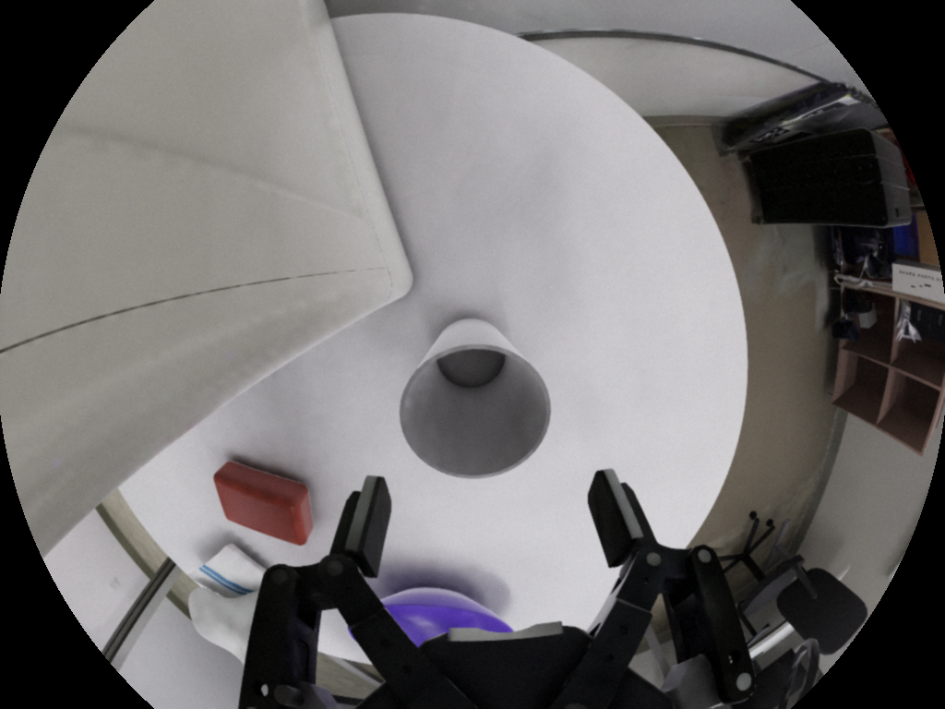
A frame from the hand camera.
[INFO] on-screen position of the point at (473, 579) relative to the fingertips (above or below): below
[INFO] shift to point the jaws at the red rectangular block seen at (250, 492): 20.9cm left, then 11.3cm down
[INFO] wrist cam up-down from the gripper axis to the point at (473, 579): 26.4cm down
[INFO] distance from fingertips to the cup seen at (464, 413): 7.0cm
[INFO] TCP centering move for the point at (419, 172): 4.4cm left, then 12.4cm up
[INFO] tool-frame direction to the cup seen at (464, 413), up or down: down
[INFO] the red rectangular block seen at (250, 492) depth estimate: 23.2cm
